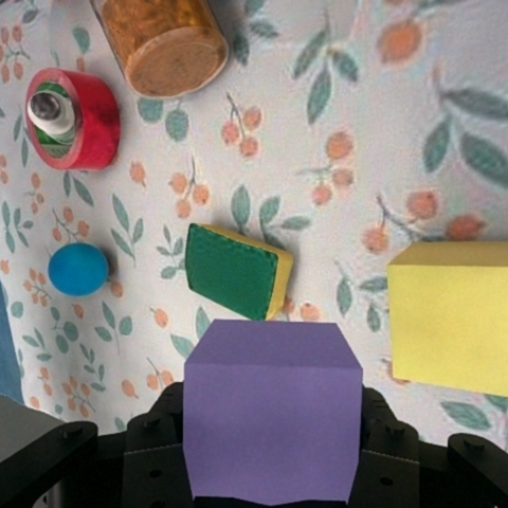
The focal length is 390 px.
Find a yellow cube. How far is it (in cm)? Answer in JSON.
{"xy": [465, 308], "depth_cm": 20.3}
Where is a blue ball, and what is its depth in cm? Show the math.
Pixel: (86, 261)
Endpoints: (77, 242), (77, 296)
Size in the image = 296 − 242 = 54 px
Physical size ≈ 6.0 cm
Depth = focal length × physical size ÷ size in the image = 390 × 6.0 ÷ 54 = 43.3 cm
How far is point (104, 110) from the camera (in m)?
0.390
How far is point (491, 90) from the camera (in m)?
0.236
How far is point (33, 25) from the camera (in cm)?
45.0
